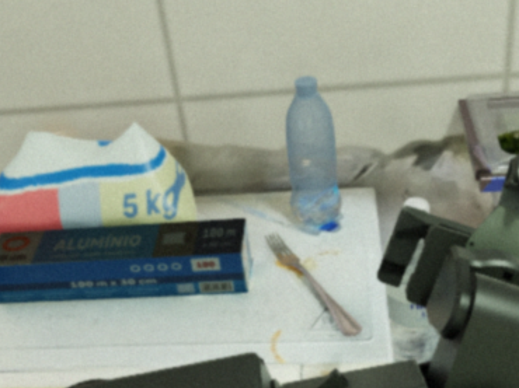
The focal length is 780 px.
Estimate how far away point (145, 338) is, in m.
0.93
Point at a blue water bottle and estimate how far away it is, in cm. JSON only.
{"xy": [309, 147], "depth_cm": 98.6}
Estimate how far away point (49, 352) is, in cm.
93.4
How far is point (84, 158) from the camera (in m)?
1.05
